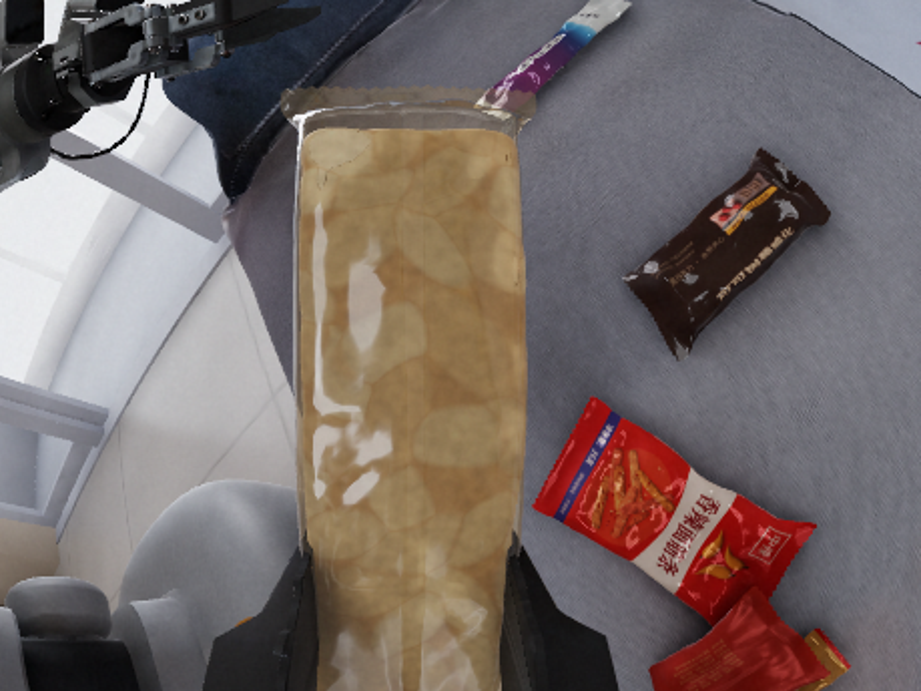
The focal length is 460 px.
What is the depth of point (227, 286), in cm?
121.2
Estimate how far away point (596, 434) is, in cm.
21.0
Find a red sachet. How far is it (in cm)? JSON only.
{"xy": [765, 645], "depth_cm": 12.4}
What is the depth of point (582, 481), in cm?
20.7
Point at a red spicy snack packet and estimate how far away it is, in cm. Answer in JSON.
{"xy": [681, 551], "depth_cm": 17.0}
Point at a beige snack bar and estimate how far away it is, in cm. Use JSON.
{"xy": [426, 406], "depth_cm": 7.1}
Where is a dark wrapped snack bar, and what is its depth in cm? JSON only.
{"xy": [783, 211], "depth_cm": 16.2}
